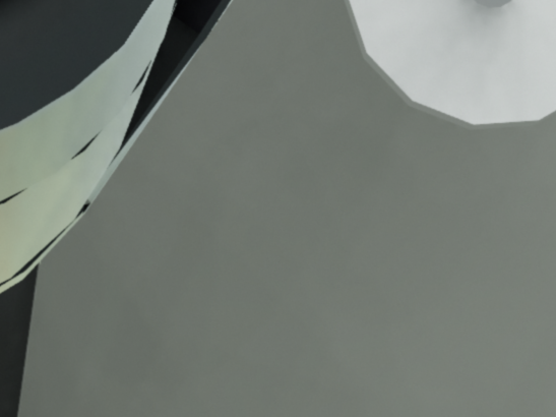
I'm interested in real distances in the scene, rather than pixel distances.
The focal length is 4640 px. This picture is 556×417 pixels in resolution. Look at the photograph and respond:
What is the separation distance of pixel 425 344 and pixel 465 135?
88 mm

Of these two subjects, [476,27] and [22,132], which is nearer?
[22,132]

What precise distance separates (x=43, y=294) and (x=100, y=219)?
0.04 m

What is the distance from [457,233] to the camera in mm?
1876

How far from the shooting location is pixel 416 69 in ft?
6.16

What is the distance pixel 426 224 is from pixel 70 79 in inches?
54.63

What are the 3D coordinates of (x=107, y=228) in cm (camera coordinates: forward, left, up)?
(186.1, 6.9, -0.8)

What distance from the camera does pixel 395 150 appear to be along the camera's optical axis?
6.168ft

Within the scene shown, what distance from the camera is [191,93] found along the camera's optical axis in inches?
73.83

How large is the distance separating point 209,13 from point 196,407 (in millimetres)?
1249

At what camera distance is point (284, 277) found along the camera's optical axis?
1.86 metres

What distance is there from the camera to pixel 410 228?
1.87m

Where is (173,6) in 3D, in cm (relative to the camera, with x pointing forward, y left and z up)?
(54.5, 1.2, 2.4)

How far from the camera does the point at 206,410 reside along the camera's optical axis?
185.1 cm

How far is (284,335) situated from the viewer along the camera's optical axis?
6.104 ft

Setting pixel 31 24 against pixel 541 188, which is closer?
pixel 31 24

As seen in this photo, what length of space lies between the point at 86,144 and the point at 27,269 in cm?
6.7

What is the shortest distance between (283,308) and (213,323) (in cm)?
2.9

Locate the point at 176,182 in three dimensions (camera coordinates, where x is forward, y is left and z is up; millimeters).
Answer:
(1868, 41, 10)

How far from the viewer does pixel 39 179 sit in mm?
531
